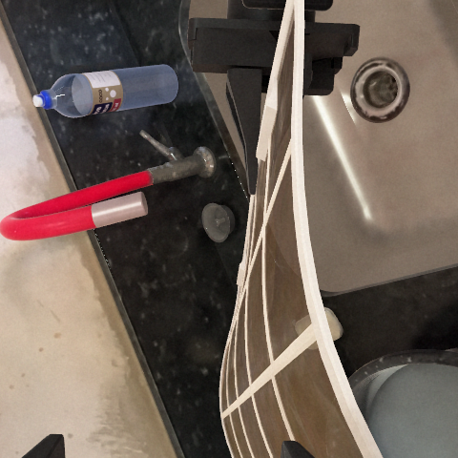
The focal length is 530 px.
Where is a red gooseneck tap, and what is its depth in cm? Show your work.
Pixel: (178, 169)
Edge pixels: (178, 149), (182, 178)
Apparent size = √((182 - 178)² + (178 - 149)²) = 29 px
Actual size ≈ 4.3 cm
Distance from the camera = focal length · actual size / apparent size = 530 · 4.3 / 29 = 78.6 cm
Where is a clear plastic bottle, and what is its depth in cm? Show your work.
Pixel: (99, 85)
Edge pixels: (112, 69), (118, 110)
Apparent size = √((118 - 112)² + (110 - 69)²) = 41 px
Actual size ≈ 5.7 cm
Distance from the camera = focal length · actual size / apparent size = 530 · 5.7 / 41 = 73.7 cm
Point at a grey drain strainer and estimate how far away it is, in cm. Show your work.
Pixel: (218, 216)
Edge pixels: (218, 204), (218, 242)
Apparent size = 242 - 204 = 38 px
Actual size ≈ 6.0 cm
Distance from the camera = focal length · actual size / apparent size = 530 · 6.0 / 38 = 83.7 cm
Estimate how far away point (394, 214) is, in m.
0.822
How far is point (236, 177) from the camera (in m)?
0.779
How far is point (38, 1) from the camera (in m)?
0.816
